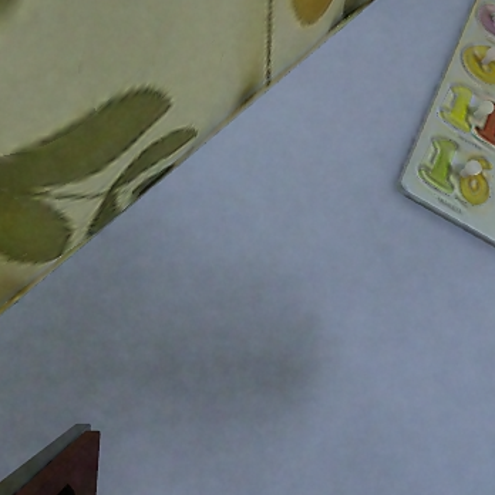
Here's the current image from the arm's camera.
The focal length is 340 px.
tcp to the spot at 454,141 along the approach axis, how far
Report lengths in centimetres. 12.1 cm.
Is the spot at 454,141 leftward or rightward of the gripper? Right.
